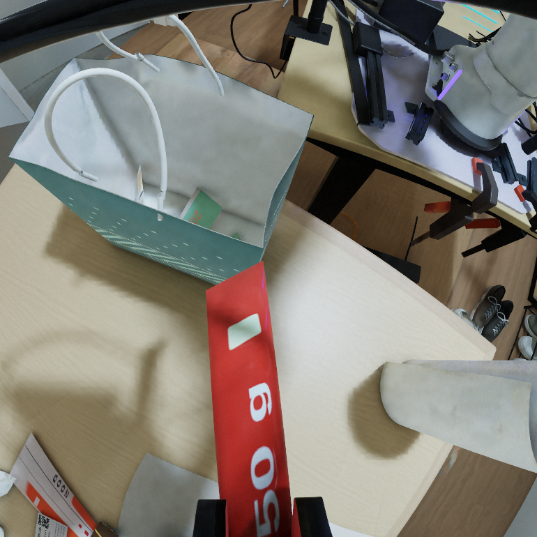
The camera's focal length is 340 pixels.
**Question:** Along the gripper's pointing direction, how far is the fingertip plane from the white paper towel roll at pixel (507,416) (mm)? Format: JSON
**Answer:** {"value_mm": 126}

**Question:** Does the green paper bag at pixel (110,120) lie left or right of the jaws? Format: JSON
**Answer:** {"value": "left"}

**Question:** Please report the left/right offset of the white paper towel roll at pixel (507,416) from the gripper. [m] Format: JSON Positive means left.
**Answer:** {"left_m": -0.208}

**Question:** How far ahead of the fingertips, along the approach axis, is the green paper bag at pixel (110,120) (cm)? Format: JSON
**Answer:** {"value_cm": 26.9}

